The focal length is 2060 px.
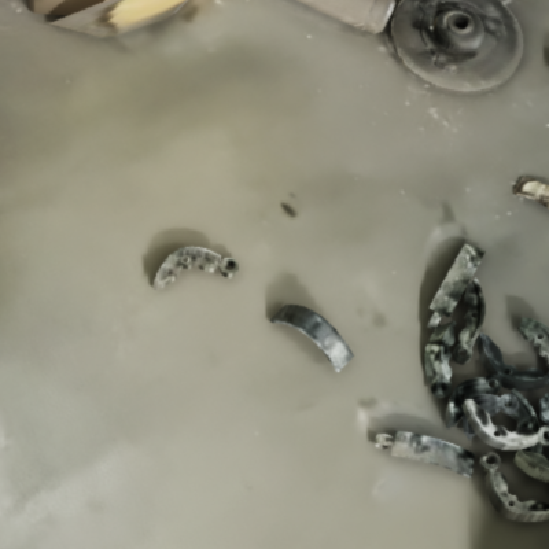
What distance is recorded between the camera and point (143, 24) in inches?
75.46

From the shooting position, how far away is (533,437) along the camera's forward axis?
1759mm

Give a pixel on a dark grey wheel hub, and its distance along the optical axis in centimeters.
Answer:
(442, 54), 192.2 centimeters

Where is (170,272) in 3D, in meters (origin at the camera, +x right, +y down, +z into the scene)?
(-0.091, -0.002, 1.816)

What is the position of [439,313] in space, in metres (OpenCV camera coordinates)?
(0.146, 0.035, 1.820)

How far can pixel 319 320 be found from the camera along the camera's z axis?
5.837 ft

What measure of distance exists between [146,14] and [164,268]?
0.823 ft

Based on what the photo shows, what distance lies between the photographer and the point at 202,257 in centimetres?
182.4

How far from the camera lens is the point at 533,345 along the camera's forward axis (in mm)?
1823

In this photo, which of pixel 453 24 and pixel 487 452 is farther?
pixel 453 24

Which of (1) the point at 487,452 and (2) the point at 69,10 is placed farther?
(2) the point at 69,10

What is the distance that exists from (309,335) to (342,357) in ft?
0.12

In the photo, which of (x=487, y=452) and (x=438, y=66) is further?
(x=438, y=66)

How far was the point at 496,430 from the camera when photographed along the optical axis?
1.76 metres

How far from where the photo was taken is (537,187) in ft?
6.18

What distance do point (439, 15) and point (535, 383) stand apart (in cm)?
36.8

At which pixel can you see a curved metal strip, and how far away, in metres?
[420,452], 1.762 metres

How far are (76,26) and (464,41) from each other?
1.181ft

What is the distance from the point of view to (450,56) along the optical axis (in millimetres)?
1921
